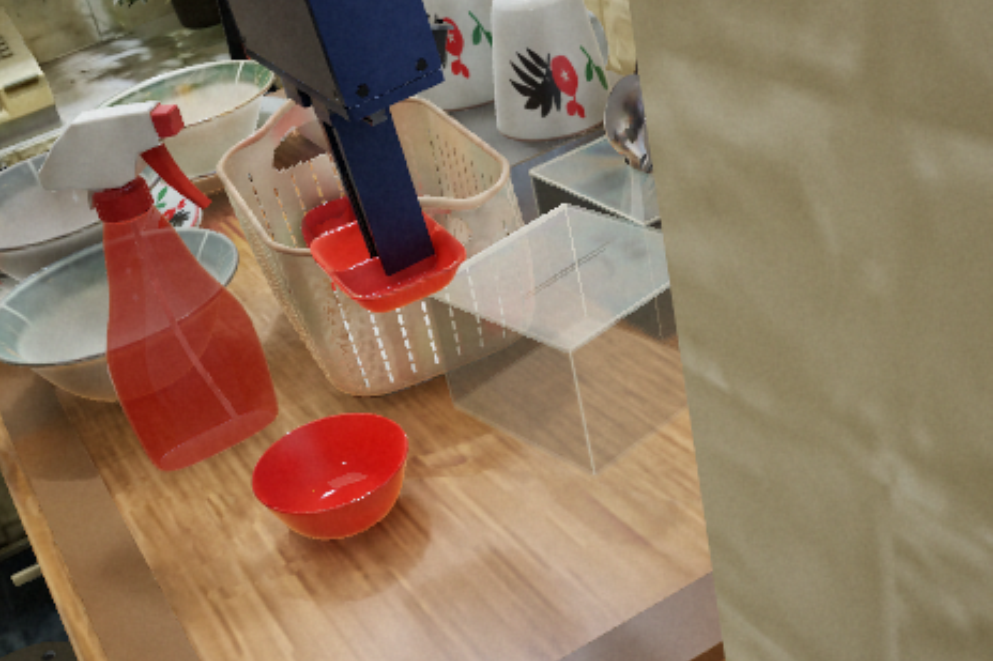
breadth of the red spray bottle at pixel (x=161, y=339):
85 mm
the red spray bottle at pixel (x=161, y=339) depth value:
717 mm
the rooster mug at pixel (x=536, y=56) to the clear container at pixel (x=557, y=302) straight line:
225 mm
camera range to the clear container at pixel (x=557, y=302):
665 mm
